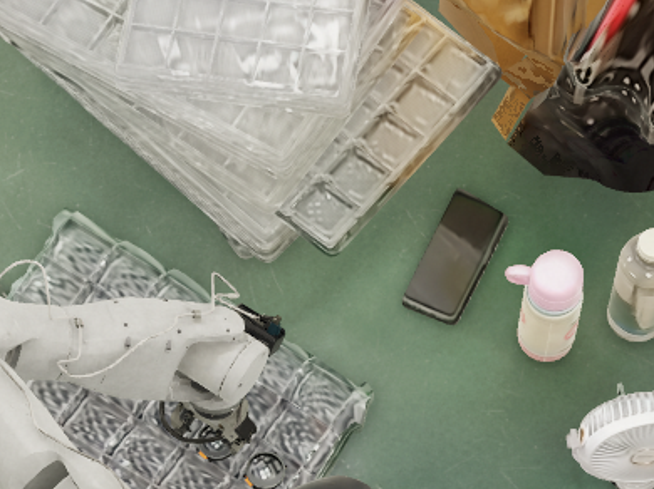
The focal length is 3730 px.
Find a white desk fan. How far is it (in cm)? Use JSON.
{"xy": [653, 447], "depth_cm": 428.8}
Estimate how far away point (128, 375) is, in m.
4.11
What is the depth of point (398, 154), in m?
4.45
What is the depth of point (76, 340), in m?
4.07
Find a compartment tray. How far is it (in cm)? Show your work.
Pixel: (431, 87)
Opposite edges: (303, 237), (457, 33)
Apparent size = √((457 − 303)² + (237 − 33)²) = 256 px
Physical size ≈ 31.4 cm
Depth = focal length × physical size / apparent size = 3730 × 31.4 / 256 = 457.5 cm
